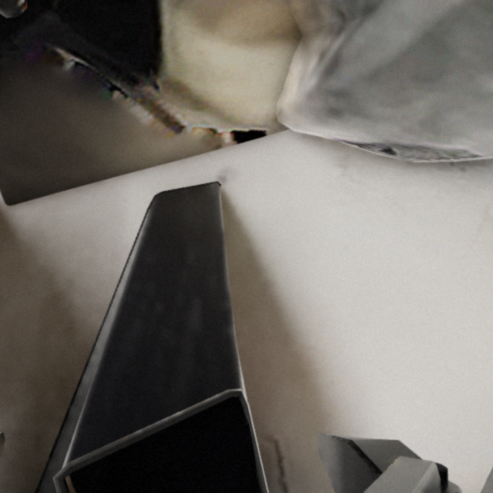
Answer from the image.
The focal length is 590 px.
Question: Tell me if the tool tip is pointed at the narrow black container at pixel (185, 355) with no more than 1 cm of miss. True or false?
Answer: False

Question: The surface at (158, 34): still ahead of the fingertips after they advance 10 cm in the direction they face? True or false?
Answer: True

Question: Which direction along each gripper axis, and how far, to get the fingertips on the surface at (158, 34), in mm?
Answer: 14 mm to the left, 198 mm up, 185 mm forward

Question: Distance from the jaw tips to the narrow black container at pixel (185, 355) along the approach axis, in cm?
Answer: 1.3 cm

